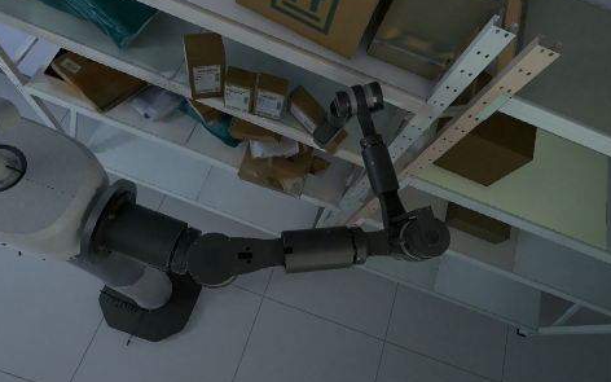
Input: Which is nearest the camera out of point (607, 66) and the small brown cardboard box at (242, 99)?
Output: point (607, 66)
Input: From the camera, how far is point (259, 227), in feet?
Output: 8 feet
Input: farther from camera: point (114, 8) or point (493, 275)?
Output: point (493, 275)
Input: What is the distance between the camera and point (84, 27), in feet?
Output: 4 feet
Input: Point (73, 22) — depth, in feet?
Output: 4 feet
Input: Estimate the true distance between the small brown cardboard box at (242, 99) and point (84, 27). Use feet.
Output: 2 feet
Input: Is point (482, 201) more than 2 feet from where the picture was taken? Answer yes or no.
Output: yes
